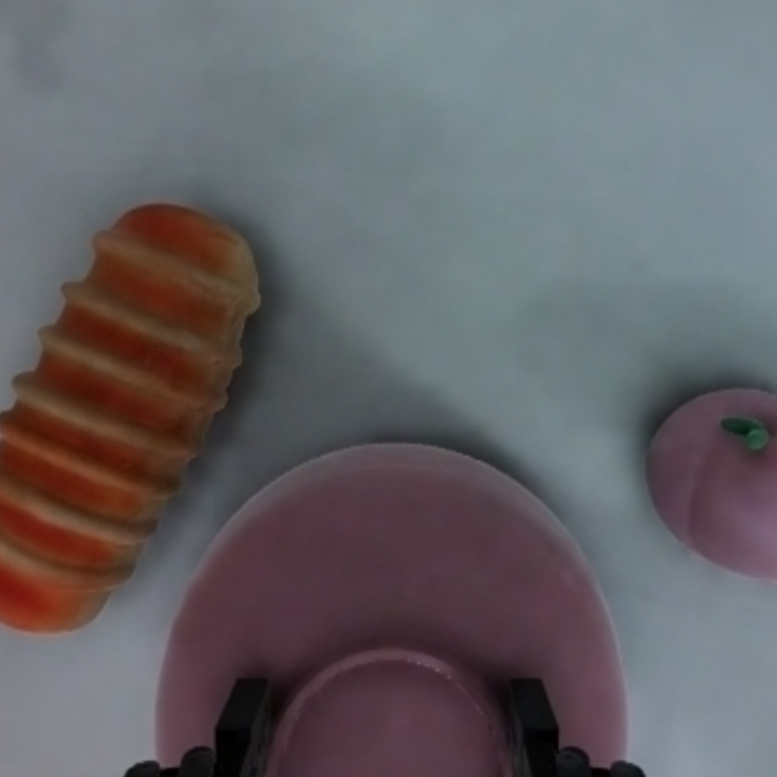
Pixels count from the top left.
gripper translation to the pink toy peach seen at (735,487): 0.10 metres right, 0.04 metres up, 0.05 metres forward
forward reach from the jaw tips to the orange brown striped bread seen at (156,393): 0.06 metres
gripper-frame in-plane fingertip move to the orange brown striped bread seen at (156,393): 0.08 metres left, 0.07 metres up
